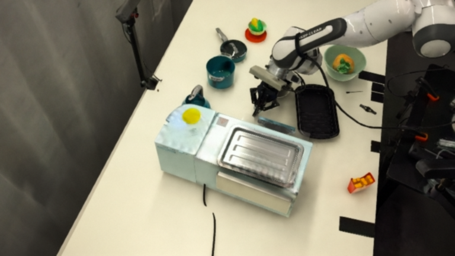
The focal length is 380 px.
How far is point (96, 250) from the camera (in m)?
1.18
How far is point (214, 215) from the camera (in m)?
1.25
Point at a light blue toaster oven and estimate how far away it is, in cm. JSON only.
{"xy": [189, 160], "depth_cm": 116.5}
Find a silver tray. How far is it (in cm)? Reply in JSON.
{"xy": [265, 155], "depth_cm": 114.5}
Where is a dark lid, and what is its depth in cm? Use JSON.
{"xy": [235, 45], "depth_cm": 162.9}
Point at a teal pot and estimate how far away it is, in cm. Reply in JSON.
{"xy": [217, 71], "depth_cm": 159.4}
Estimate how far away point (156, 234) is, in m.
1.21
